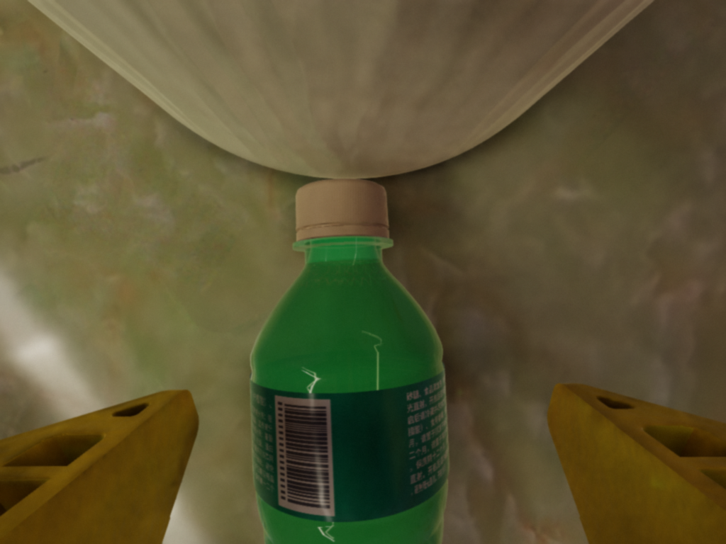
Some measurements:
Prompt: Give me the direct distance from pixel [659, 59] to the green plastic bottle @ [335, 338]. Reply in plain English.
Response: As the crow flies, pixel [659, 59] to the green plastic bottle @ [335, 338] is 7.4 inches.

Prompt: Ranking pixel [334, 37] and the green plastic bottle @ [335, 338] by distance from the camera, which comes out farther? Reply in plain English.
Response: Out of pixel [334, 37] and the green plastic bottle @ [335, 338], the one further from the camera is the green plastic bottle @ [335, 338].

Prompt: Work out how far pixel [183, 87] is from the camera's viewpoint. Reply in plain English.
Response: The camera's distance to pixel [183, 87] comes out to 3.5 inches.

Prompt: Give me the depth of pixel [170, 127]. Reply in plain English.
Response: The camera's distance to pixel [170, 127] comes out to 6.1 inches.

